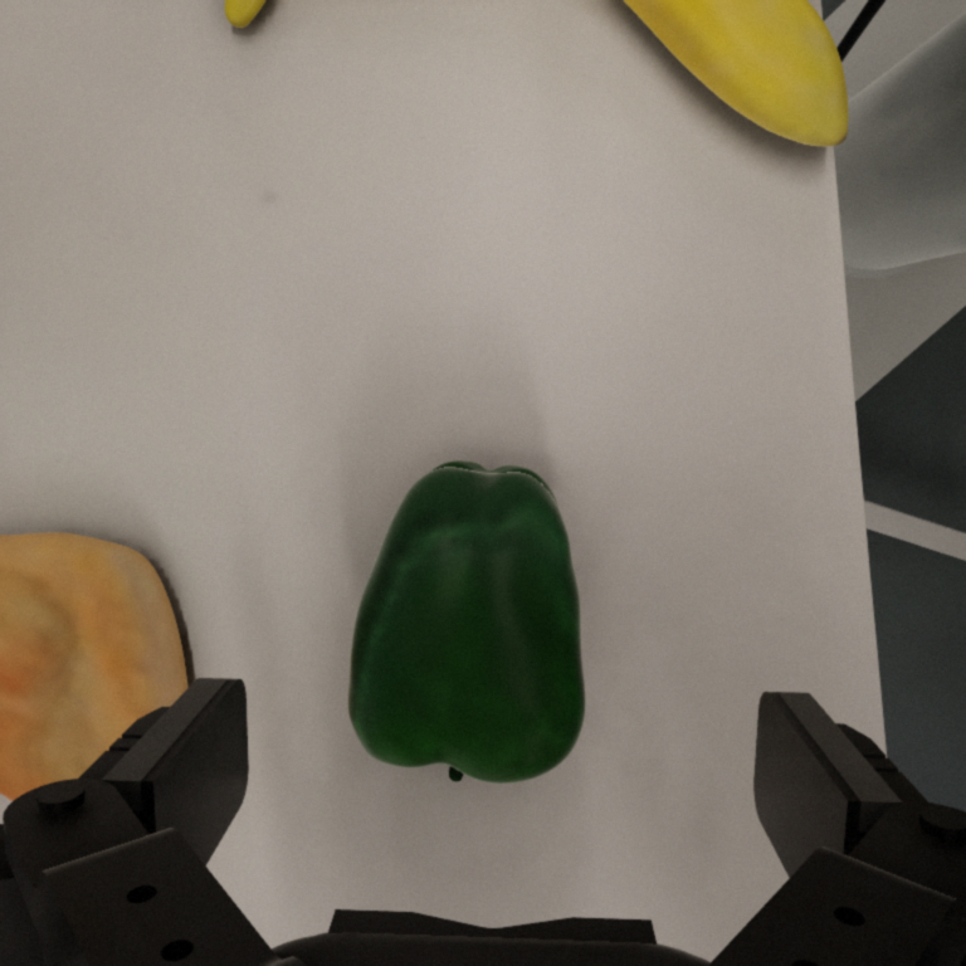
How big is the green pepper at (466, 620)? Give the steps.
True size ≈ 9.3 cm
Opposite edges: (466, 460), (466, 774)
Size in the image = 774 − 460 = 314 px
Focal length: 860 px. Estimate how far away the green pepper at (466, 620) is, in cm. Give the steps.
Distance from the camera = focal length × true size ÷ size in the image = 860 × 9.3 ÷ 314 = 25.5 cm
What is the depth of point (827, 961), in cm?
6.9
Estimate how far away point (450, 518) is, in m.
0.24
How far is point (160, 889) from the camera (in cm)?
7.7
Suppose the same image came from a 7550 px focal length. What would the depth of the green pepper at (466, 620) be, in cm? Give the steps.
Distance from the camera = focal length × true size ÷ size in the image = 7550 × 9.3 ÷ 314 = 223.6 cm
